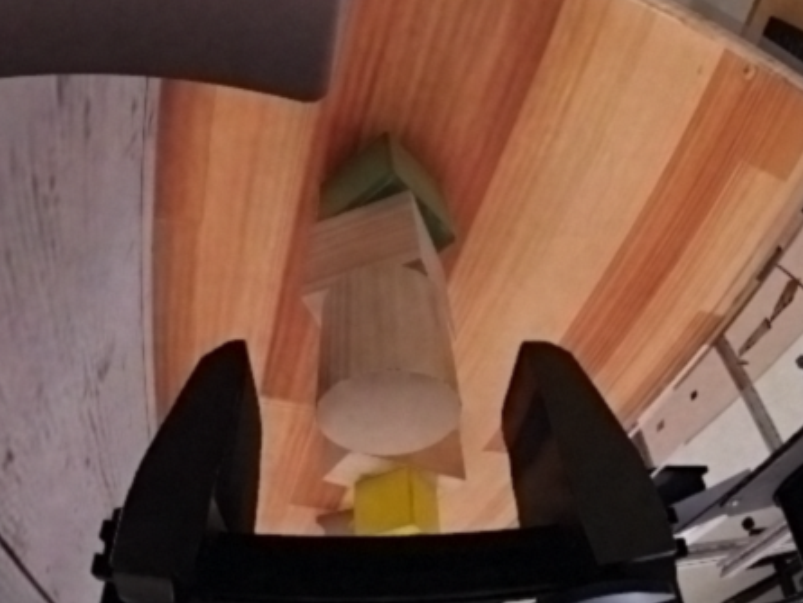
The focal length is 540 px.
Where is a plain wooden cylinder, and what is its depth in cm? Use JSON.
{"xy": [374, 381], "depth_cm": 9.6}
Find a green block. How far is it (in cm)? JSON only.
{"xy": [383, 168], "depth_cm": 14.1}
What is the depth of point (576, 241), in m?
0.18
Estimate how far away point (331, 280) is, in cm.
12.3
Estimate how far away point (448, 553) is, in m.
0.07
